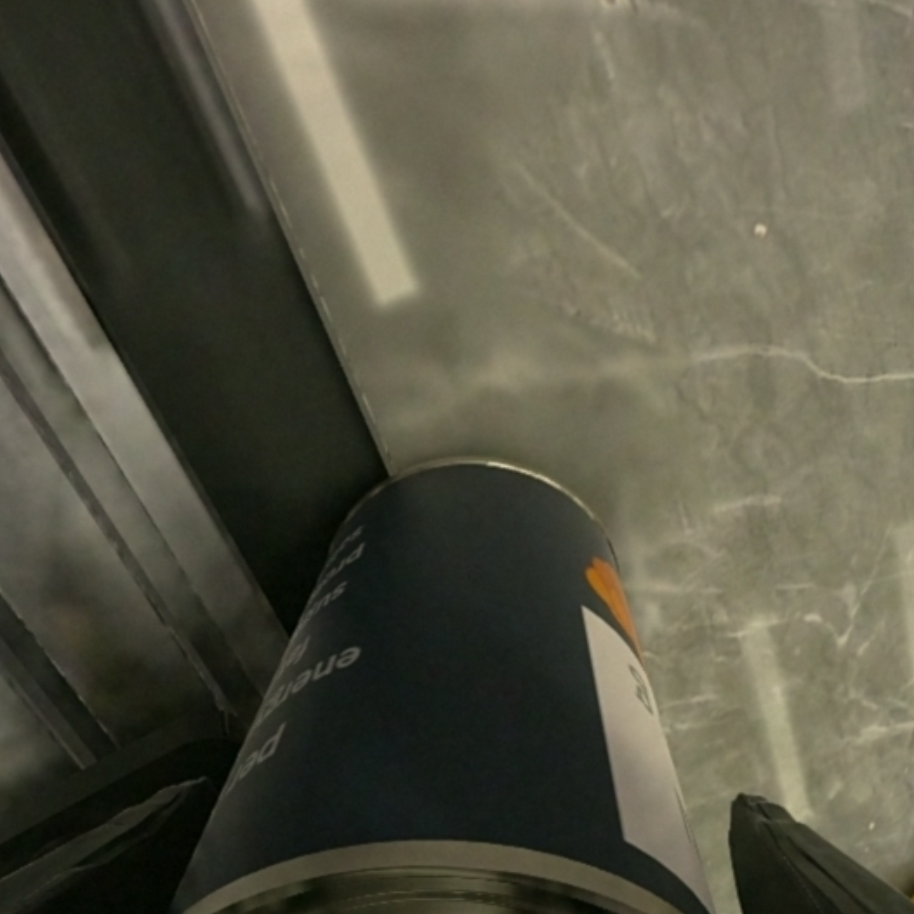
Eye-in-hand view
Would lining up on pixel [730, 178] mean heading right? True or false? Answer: true
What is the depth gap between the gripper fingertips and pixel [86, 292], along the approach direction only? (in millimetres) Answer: around 66 mm
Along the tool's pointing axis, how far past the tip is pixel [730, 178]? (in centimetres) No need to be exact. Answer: around 13 cm
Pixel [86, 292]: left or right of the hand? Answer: left
